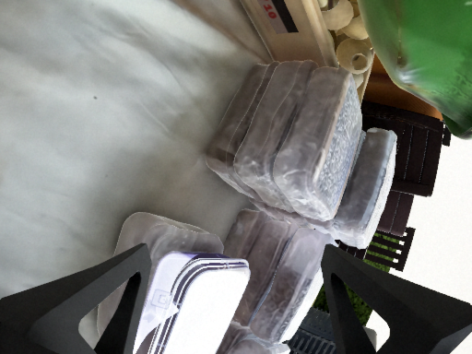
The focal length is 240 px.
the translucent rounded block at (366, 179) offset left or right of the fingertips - Right 145 millimetres.
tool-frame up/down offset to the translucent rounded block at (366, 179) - Down 20 millimetres.
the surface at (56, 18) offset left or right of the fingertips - Left 113 millimetres.
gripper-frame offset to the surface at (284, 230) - Right 54 millimetres, down 84 millimetres and forward 140 millimetres.
